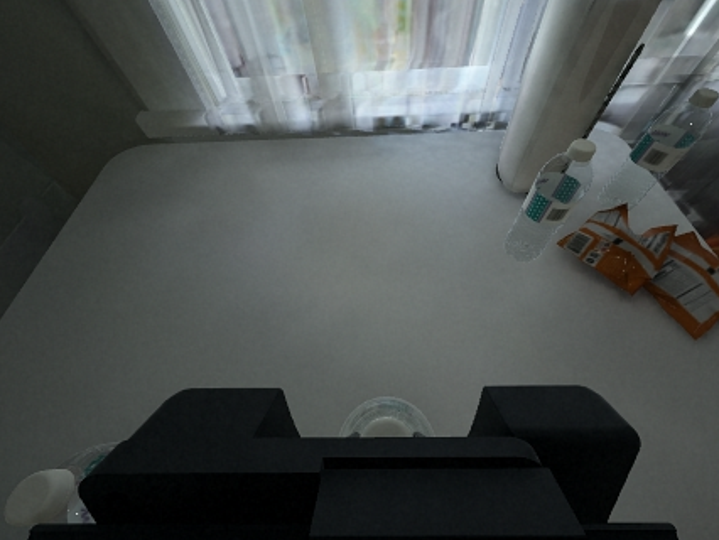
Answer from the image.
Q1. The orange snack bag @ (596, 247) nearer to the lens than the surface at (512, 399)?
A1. no

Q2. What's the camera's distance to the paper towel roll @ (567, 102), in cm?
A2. about 42 cm

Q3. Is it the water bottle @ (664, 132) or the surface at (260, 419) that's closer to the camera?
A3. the surface at (260, 419)

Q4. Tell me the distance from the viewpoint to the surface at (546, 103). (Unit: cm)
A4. about 43 cm

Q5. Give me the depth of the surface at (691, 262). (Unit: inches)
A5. about 16 in

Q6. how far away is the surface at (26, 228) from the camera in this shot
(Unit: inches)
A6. about 35 in

